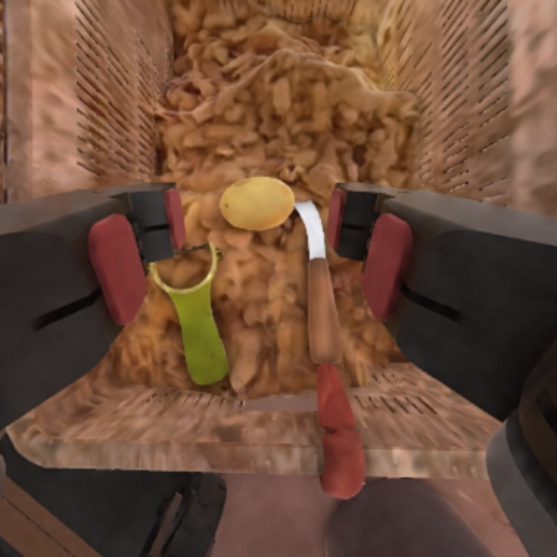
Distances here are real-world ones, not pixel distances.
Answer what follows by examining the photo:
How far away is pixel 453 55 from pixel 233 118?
227 millimetres

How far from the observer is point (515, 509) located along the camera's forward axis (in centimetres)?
4.2

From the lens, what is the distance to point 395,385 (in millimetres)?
222

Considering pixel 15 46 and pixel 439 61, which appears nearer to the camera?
pixel 15 46

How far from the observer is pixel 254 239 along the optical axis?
23.2 centimetres

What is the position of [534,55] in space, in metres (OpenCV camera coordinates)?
(0.163, -0.145, 0.160)

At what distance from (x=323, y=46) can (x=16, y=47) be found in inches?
15.36

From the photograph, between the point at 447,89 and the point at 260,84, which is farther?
the point at 260,84

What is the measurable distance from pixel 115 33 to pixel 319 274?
1.001 ft

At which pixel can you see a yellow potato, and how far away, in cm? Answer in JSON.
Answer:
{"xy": [264, 211], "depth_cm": 19.7}

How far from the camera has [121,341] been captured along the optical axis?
0.206 m

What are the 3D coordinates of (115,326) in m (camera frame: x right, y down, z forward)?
(-0.053, 0.015, 0.070)

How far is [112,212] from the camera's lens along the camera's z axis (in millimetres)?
72

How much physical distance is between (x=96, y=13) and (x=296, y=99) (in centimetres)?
19.9

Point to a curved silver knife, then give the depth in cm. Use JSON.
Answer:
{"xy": [321, 327], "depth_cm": 19.9}

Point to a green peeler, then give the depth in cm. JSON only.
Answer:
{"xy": [199, 339], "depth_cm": 18.8}

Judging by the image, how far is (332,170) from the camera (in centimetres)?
26.6

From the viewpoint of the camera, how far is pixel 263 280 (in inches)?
8.72

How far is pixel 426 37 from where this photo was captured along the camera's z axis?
0.259 m

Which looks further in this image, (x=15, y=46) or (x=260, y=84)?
(x=260, y=84)
